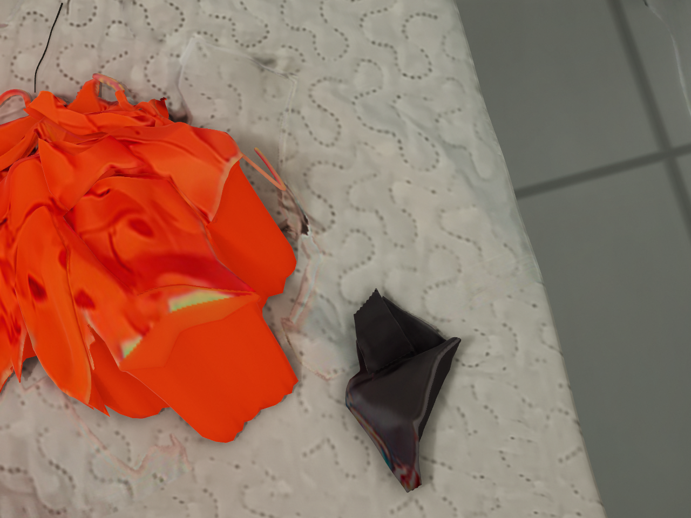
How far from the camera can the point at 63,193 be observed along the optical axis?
0.495 meters

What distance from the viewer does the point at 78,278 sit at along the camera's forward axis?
487mm

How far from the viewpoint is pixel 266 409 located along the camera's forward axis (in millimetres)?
544

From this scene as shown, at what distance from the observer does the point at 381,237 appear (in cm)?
56.8

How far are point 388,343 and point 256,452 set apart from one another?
3.52 inches

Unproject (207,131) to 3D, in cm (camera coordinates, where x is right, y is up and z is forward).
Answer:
(-6.8, 6.3, 51.3)

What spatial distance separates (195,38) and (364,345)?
0.195 metres

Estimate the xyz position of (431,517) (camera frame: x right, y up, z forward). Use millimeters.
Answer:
(45, -135, 543)

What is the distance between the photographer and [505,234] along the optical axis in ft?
1.901

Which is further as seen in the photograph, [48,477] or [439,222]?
[439,222]

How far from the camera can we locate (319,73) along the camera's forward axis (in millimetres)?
580

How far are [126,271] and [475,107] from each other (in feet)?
0.734

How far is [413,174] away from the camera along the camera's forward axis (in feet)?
1.892

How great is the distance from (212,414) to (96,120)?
0.516ft

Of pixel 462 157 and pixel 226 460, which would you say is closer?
pixel 226 460

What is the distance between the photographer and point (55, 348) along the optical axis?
513 mm
